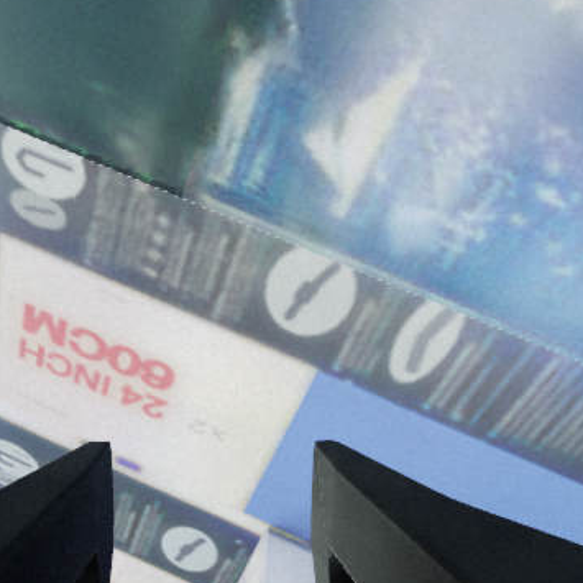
What's the length of the vector from the spot at pixel (189,183) to the spot at pixel (74,560) in centimetres? No need to be exact.
My estimate is 19 cm.
What's the distance from my viewpoint to the spot at pixel (204,388) in centimetres? No need to be exact.
33 cm, roughly.
How far back from the lens is the spot at pixel (74,560) in centimetres? No need to be exact.
Around 8 cm.
10 cm — is the spot at pixel (311,78) closer than that to the camera? (Y/N)
N.
Need to know if the spot at pixel (189,183) is further from the camera than the spot at pixel (30,360). (Y/N)
N.
